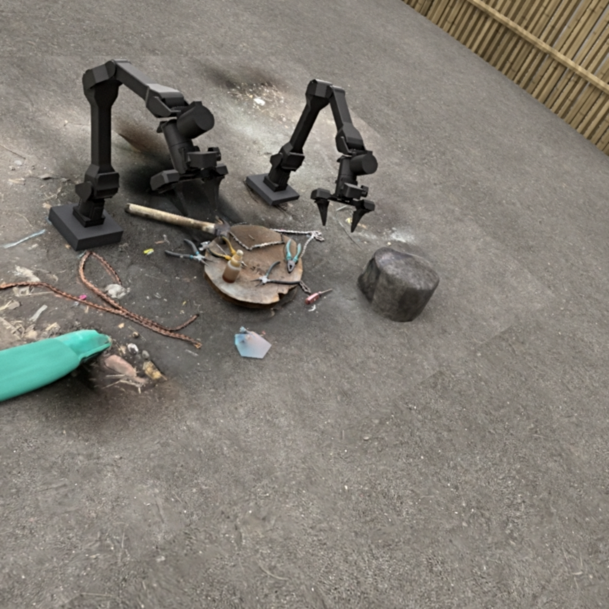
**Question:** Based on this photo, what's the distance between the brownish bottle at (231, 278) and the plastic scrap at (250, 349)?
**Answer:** 21 centimetres

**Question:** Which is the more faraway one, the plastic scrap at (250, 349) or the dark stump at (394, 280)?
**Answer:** the dark stump

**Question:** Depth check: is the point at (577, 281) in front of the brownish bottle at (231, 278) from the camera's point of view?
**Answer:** no

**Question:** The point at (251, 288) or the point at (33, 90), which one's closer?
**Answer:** the point at (251, 288)

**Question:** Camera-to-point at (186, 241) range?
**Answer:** 202 centimetres

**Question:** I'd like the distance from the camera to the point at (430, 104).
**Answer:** 370 centimetres

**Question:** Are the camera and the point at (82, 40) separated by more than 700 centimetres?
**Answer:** no

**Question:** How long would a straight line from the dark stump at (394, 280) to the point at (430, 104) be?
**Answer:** 190 centimetres

